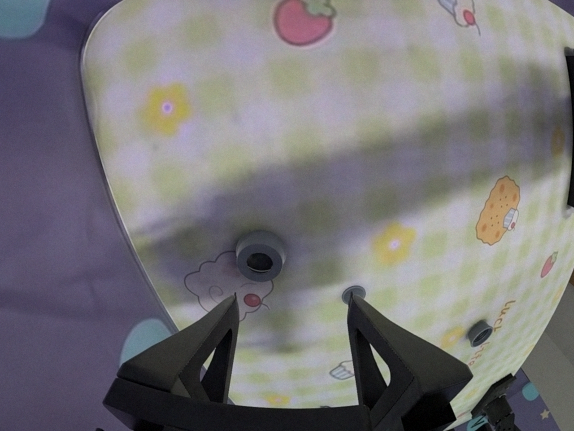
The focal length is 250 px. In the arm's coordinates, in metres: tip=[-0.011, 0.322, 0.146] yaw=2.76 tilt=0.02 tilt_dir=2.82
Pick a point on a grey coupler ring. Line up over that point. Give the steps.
Grey coupler ring: at (481, 336)
Going straight down, the gripper lands at: (290, 252)
Error right in the image ≈ 0.248 m
Error up in the image ≈ -0.138 m
Image right, in the arm's axes = (cos(yaw), sin(yaw)) = (cos(2.76), sin(2.76)) = (-0.928, 0.372)
Image up, in the arm's axes = (-sin(yaw), cos(yaw)) = (-0.372, -0.928)
Move = error right · image right + error up · image up = 0.248 · (-0.928, 0.372) + (-0.138) · (-0.372, -0.928) = (-0.179, 0.220) m
Goal = tip + move = (-0.011, 0.322) + (-0.179, 0.220) = (-0.190, 0.542) m
Length of the move = √((-0.179)² + 0.220²) = 0.284 m
Lined up to begin with (within 0.02 m)? 0.284 ≥ 0.02, so no
